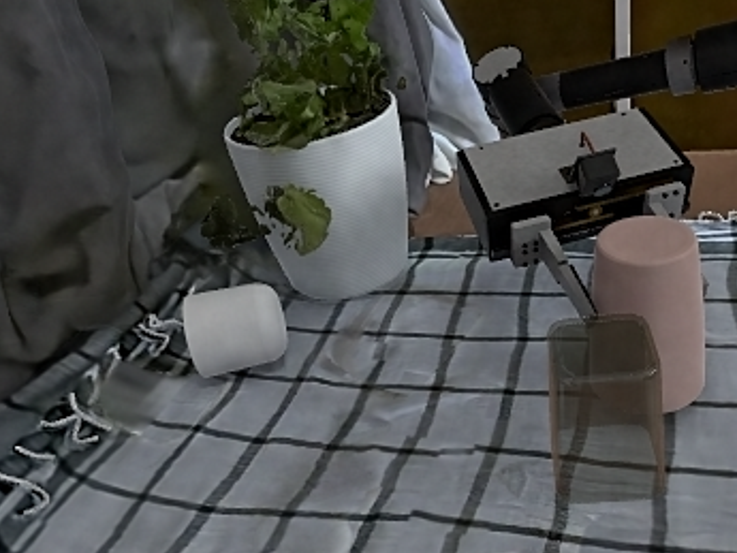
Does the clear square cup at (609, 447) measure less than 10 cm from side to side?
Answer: Yes
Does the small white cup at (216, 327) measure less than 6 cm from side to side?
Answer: No
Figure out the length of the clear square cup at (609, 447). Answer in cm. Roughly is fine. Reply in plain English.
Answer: Maybe 11 cm.
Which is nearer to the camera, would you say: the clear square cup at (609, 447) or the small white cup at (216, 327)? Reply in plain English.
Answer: That would be the clear square cup.
